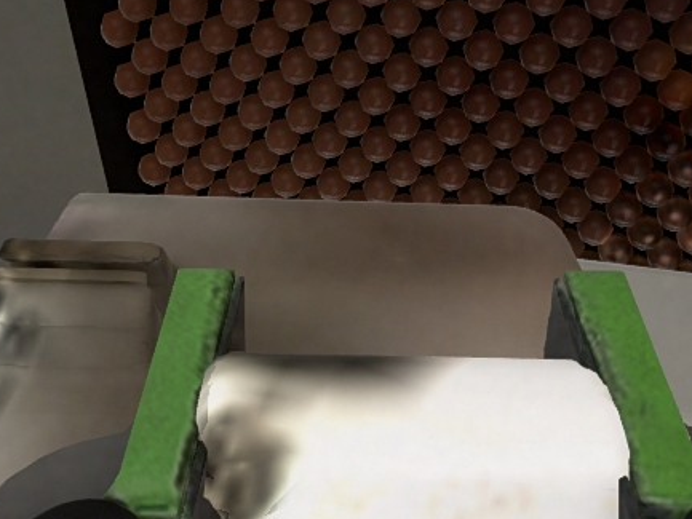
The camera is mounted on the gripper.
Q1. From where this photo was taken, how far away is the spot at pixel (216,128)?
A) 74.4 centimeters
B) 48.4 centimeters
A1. B) 48.4 centimeters

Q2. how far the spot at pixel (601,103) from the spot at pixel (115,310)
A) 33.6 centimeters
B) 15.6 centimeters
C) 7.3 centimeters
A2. A) 33.6 centimeters

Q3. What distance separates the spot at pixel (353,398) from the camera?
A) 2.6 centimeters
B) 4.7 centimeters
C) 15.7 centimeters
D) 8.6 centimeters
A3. D) 8.6 centimeters

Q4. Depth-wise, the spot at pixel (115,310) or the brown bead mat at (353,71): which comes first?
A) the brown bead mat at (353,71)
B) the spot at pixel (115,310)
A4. B) the spot at pixel (115,310)

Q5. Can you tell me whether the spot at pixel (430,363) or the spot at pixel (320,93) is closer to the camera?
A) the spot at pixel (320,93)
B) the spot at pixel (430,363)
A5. B) the spot at pixel (430,363)

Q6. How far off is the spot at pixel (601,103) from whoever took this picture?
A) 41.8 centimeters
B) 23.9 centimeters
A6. A) 41.8 centimeters

